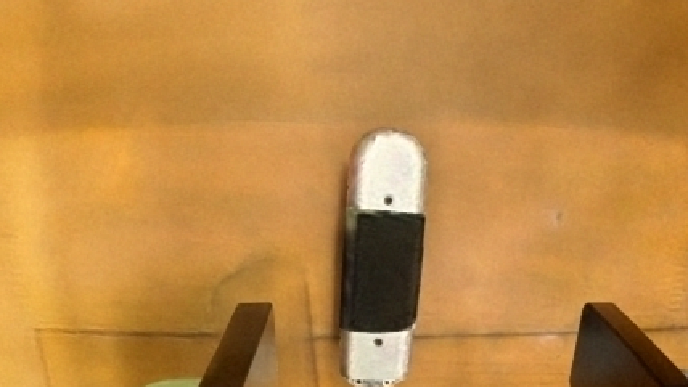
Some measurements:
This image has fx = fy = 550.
Moving forward 3.8 cm along where it's aimed, does the hand stay short of the spot at pixel (x=299, y=347)? (Y/N)
Y.
Where is the spot at pixel (x=537, y=58) relative to my fingertips, in my own frame? Roughly is fine.
5 cm to the right / 6 cm up / 8 cm forward.
Is the spot at pixel (x=299, y=347) on the gripper's line, within 4 cm? (Y/N)
N.
